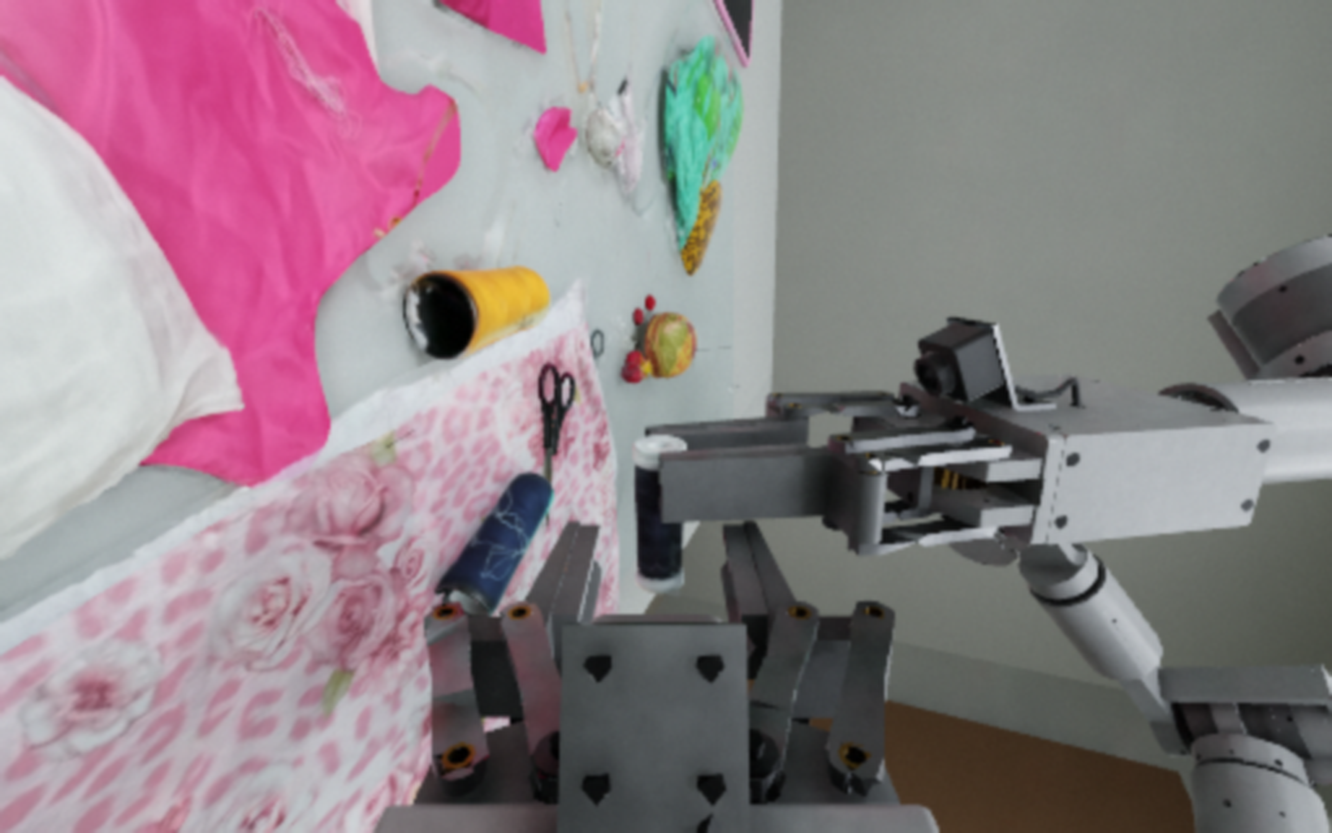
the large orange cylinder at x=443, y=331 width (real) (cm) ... 4.4
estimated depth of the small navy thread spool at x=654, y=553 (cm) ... 22.2
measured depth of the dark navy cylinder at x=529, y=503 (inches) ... 16.2
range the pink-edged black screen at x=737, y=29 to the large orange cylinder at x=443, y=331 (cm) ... 73.1
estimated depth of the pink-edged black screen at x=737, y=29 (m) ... 0.835
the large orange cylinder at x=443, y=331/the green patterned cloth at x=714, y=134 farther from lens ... green patterned cloth
